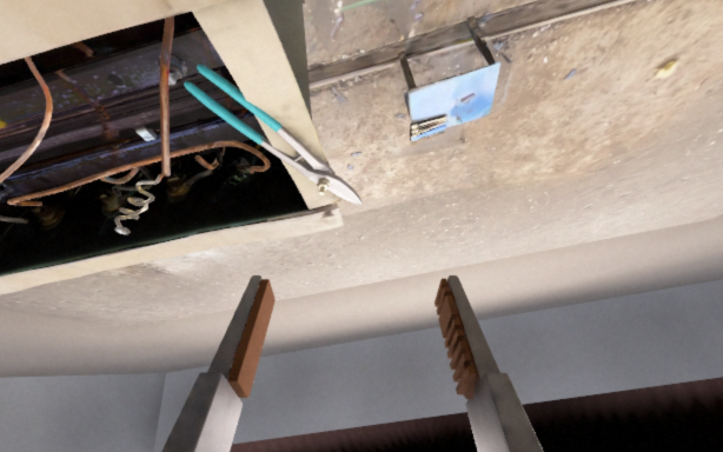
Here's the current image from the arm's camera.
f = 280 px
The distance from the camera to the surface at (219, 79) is 23 centimetres.
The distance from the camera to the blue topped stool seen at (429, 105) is 86 centimetres.
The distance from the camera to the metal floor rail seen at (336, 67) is 91 centimetres.
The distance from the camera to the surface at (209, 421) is 7 centimetres.
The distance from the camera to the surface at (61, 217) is 49 centimetres.
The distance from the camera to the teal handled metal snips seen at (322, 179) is 33 centimetres.
